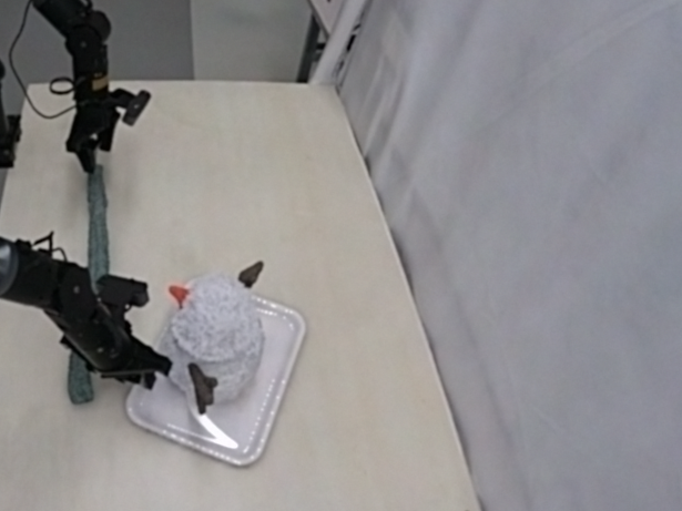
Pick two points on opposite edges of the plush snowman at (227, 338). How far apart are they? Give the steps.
Actual size ≈ 13.9 cm
Edges: (163, 340), (266, 337)
Apparent size = √((266 - 163)² + (340 - 337)²) = 103 px
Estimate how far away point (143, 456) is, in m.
0.675
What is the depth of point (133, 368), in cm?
62.7
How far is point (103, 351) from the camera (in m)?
0.598
